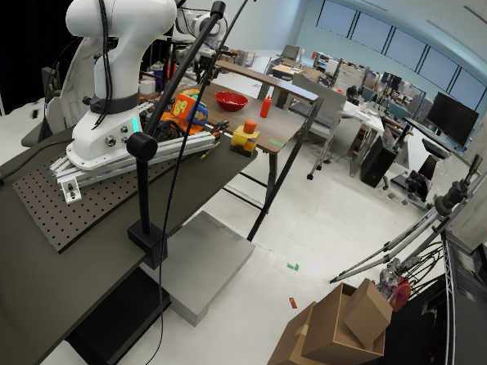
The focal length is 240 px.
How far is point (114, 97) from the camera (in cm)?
46.2
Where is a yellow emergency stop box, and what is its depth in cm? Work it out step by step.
Pixel: (241, 137)
Edges: (239, 154), (251, 119)
Size in pixels = √((251 − 239)² + (154 − 119)²) = 37 px
Physical size ≈ 11.8 cm
Depth = focal length × physical size / size in pixels = 240 × 11.8 / 37 = 76.5 cm
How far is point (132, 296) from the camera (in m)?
0.86
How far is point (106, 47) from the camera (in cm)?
36.9
